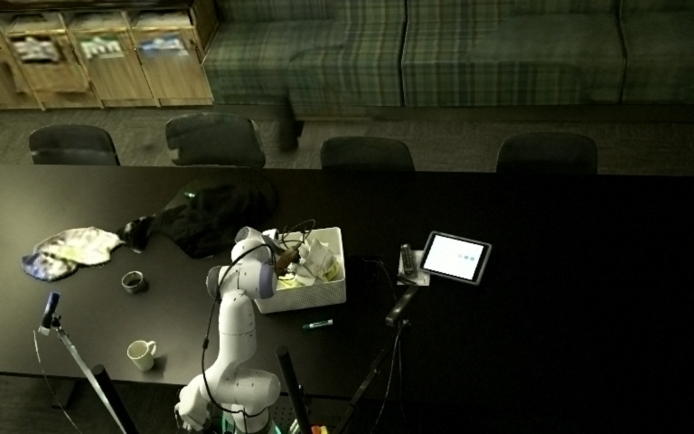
What distance separates pixel (x=63, y=326) from the note sheet at (x=421, y=278)?
Looks like 1.51 m.
Which one's further back, pixel (x=575, y=340) or the black cloth at (x=201, y=206)?
That's the black cloth at (x=201, y=206).
camera to the tablet at (x=441, y=261) distance pls
That's 3.15 m.
Determine whether pixel (x=63, y=326) is located at a distance greater than 2 m from the camera.
Yes
Compare pixel (x=234, y=404) with the white mug at (x=141, y=355): which one is closer to the camera?
That would be pixel (x=234, y=404).
What distance separates the note sheet at (x=421, y=278) from the camera?
3.16 m from the camera.
